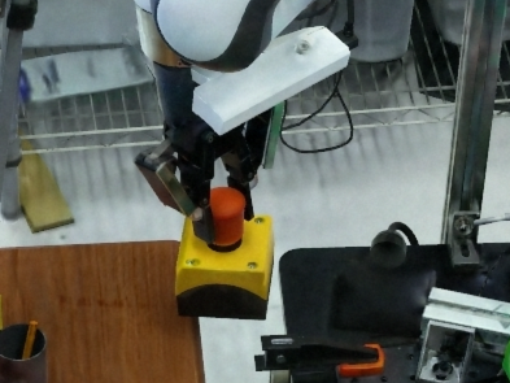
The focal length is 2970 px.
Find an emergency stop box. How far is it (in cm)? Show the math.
Position in the image: (201, 283)
Edge pixels: (221, 317), (229, 186)
Size in pixels = √((229 - 221)² + (317 - 186)²) = 131 px
True size ≈ 11.3 cm
Distance from the camera = focal length × true size / size in pixels = 2970 × 11.3 / 131 = 256.2 cm
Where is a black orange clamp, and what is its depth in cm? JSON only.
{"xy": [286, 347], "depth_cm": 247.4}
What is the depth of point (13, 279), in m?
2.543
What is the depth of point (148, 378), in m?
2.466
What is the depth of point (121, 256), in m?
2.575
